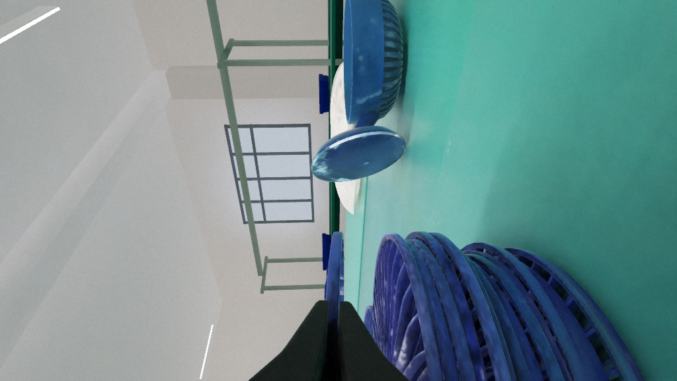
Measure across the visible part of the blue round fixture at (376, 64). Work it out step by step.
Actual size ≈ 18.8 cm
Edge pixels: (353, 179), (390, 2)
Size in pixels = √((390 - 353)² + (179 - 2)²) = 181 px
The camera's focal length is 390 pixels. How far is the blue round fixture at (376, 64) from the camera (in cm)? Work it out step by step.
Depth = focal length × actual size / size in pixels = 390 × 18.8 / 181 = 40.5 cm
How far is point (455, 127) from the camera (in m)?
0.262
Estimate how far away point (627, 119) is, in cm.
11.6
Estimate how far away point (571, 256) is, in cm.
14.3
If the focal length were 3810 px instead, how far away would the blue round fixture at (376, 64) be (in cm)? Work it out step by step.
Depth = focal length × actual size / size in pixels = 3810 × 18.8 / 181 = 395.7 cm
